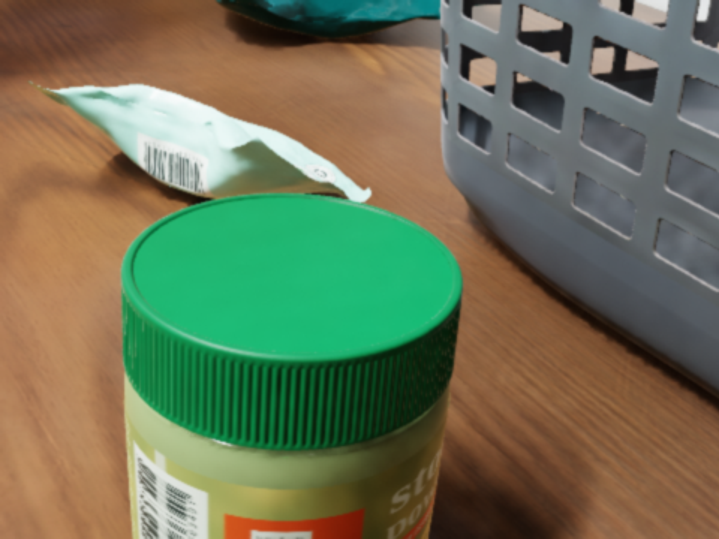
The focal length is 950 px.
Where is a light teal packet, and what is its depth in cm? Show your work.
Position in the image: (258, 160)
Opposite edges: (34, 88), (314, 193)
Span in pixels = sqrt((314 - 34)**2 + (193 - 88)**2) = 299 px
Real span ~ 11.3 cm
Distance from the camera = focal length * real span / span in pixels = 950 * 11.3 / 299 = 35.9 cm
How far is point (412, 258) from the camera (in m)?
0.196
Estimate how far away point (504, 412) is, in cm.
29.0
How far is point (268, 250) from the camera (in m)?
0.191
